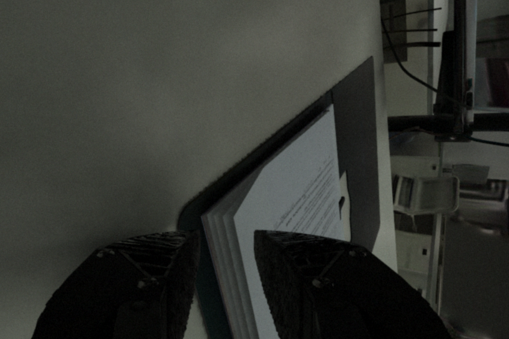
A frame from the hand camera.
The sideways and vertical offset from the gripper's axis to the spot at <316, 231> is 0.083 m right and 0.036 m down.
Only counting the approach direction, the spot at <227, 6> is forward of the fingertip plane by 0.047 m.
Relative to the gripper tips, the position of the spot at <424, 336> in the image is lower.
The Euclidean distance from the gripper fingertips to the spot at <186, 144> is 0.051 m.
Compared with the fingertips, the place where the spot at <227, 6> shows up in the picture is higher.
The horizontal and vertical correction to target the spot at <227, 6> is 0.001 m right and 0.123 m up.
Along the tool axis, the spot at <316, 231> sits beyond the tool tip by 0.139 m.
